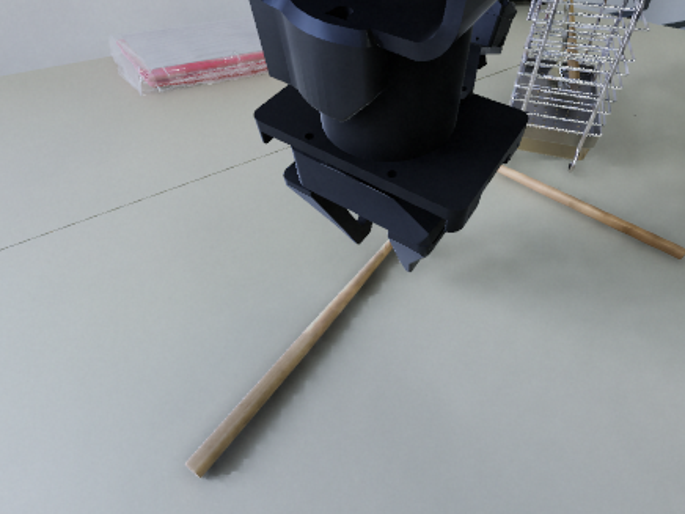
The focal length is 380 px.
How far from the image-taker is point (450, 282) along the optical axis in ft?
0.805

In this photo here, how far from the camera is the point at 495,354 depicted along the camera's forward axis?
8.06 inches

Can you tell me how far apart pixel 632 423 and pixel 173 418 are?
8.79 inches

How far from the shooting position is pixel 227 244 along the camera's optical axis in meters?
0.283

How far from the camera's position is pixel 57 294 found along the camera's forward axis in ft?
0.839

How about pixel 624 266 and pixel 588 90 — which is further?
pixel 588 90

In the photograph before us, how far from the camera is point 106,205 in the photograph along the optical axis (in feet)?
1.064

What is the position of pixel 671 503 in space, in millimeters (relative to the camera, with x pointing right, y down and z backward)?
(140, 105, -148)

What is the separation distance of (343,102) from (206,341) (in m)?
0.159

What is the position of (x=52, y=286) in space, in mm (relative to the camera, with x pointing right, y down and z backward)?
(-183, 20, -261)

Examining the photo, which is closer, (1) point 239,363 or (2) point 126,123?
(1) point 239,363

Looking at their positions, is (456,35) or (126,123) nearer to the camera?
(456,35)

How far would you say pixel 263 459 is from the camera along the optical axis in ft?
0.572

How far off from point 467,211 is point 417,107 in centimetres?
4.0

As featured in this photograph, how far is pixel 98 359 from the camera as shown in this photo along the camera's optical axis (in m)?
0.219

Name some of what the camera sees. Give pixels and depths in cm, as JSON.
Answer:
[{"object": "wooden chopstick", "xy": [274, 374], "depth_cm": 19.5}, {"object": "wire basket", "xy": [566, 135], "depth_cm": 31.9}, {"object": "plastic package", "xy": [223, 41], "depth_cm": 55.1}]

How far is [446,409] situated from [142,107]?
0.463 m

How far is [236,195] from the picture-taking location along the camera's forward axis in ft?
1.073
